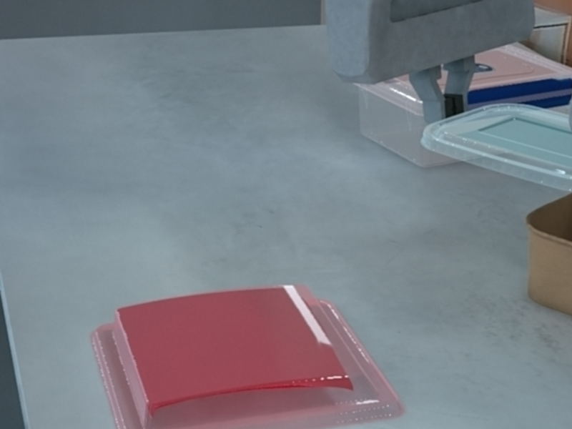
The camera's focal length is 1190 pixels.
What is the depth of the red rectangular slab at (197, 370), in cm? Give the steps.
Real span: about 16.9 cm
Endpoints: (103, 385), (362, 345)
Span in the image = sqrt((362 - 103)^2 + (385 - 345)^2) = 262 px
Depth = focal length * real span / span in the image = 1190 * 16.9 / 262 = 76.8 cm
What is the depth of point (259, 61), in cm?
144.5
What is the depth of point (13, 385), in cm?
216.2
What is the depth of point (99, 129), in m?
1.190
